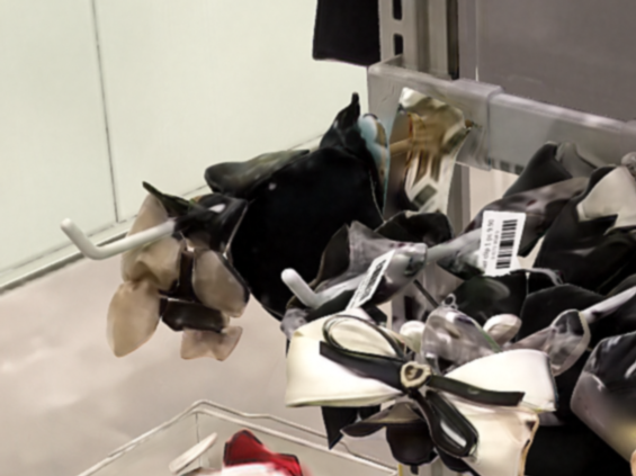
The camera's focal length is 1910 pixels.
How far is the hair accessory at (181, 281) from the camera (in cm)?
83.1
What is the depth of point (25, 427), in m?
2.098
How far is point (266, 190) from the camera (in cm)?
83.7
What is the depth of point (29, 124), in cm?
236.9
